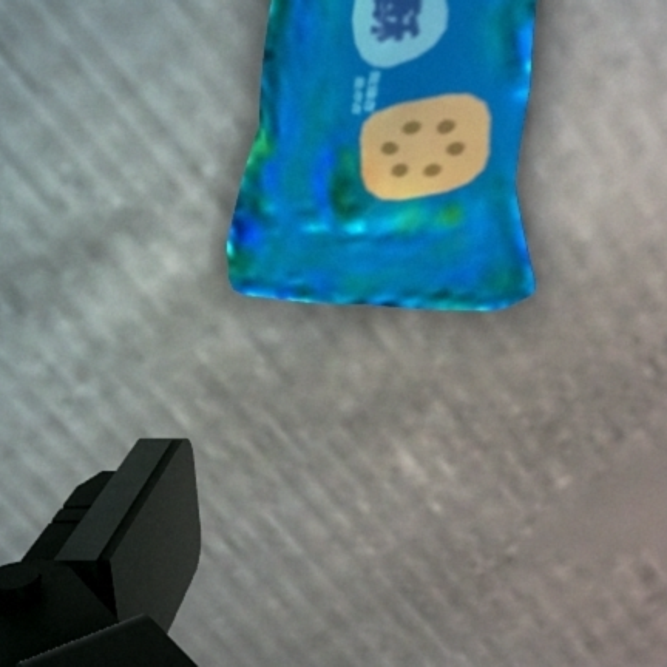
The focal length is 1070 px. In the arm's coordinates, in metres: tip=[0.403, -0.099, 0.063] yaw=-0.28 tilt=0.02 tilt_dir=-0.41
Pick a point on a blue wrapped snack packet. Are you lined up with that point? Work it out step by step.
Blue wrapped snack packet: at (420, 141)
Going straight down, the gripper lands at: (468, 289)
Offset right in the picture ≈ -0.010 m
Offset up in the picture ≈ 0.038 m
Picture right, in the arm's axes = (cos(yaw), sin(yaw)) = (cos(-0.28), sin(-0.28)) = (0.961, -0.276)
Picture up, in the arm's axes = (-sin(yaw), cos(yaw)) = (0.276, 0.961)
Move = offset right × picture right + offset up × picture up = -0.010 × (0.961, -0.276) + 0.038 × (0.276, 0.961) = (0.001, 0.039) m
New position = tip + move = (0.403, -0.099) + (0.001, 0.039) = (0.404, -0.060) m
Distance to move = √(0.001² + 0.039²) = 0.039 m
Lined up (within 0.02 m)? 0.039 ≥ 0.02, so no
